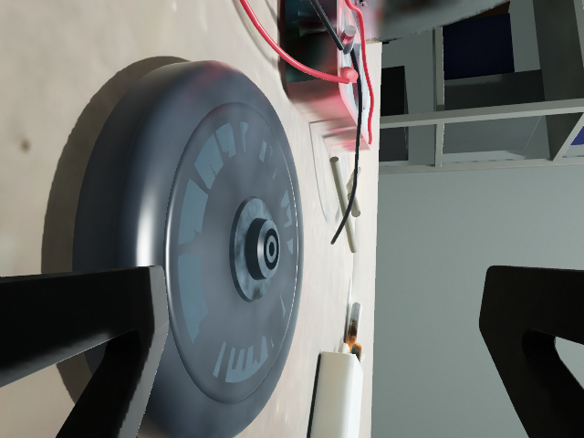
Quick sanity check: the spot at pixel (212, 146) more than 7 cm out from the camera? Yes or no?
Yes.
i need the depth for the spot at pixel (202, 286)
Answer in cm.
That's 13.3 cm.
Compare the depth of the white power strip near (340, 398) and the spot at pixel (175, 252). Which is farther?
The more distant is the white power strip near (340, 398).
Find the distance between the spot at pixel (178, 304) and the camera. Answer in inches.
Around 4.7 in.
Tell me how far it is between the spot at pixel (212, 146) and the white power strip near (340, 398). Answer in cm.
My estimate is 26.3 cm.
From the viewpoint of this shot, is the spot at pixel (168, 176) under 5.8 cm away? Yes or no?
No.
